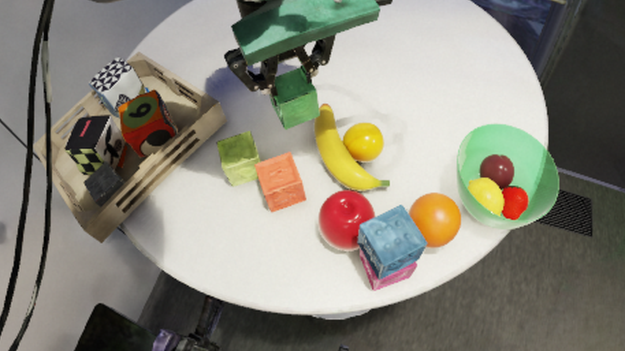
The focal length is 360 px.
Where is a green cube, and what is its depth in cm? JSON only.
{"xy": [293, 105], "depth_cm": 47.3}
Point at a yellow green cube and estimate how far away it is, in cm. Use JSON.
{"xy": [245, 153], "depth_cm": 51.3}
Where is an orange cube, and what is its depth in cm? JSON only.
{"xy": [287, 182], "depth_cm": 48.5}
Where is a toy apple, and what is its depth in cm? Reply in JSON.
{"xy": [335, 209], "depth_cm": 43.3}
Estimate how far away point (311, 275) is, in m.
0.467
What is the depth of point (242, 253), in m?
0.493
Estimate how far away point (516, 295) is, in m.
1.358
